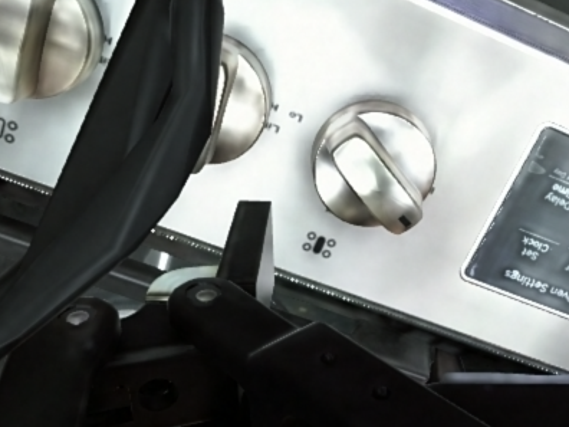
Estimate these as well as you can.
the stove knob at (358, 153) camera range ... 26.0 centimetres
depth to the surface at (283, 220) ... 31.2 centimetres
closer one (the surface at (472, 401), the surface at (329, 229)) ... The surface at (472, 401)
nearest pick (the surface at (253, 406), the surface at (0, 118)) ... The surface at (253, 406)
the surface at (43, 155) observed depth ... 30.5 centimetres
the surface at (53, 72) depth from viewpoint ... 27.2 centimetres
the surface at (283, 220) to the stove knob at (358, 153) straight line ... 6.4 centimetres
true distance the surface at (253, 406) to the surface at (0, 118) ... 23.9 centimetres
